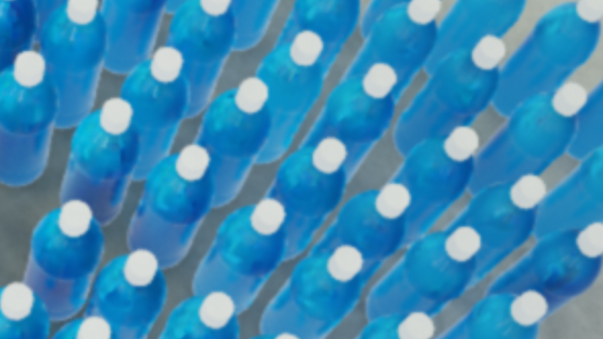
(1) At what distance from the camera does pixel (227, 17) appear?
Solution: Its depth is about 157 cm.
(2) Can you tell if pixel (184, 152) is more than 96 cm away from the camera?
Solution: Yes
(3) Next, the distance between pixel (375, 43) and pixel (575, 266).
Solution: 35 cm or so.
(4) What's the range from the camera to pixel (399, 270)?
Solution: Maybe 158 cm.
